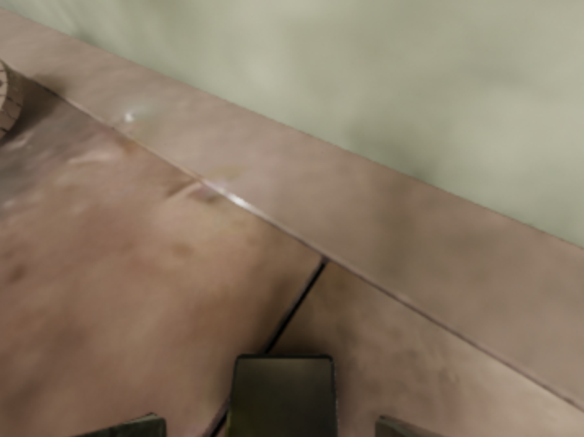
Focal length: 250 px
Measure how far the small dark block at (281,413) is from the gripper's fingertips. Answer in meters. 0.018 meters, roughly.
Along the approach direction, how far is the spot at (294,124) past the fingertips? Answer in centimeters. About 16.8 centimeters, forward only.
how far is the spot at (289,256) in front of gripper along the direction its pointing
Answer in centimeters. 7.7 centimeters ahead.
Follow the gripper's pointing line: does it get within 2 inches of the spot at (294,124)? nope
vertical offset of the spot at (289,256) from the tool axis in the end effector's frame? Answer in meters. It's 0.029 meters up in the gripper's frame.
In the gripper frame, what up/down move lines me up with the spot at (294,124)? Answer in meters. You'd move 0.127 meters up.
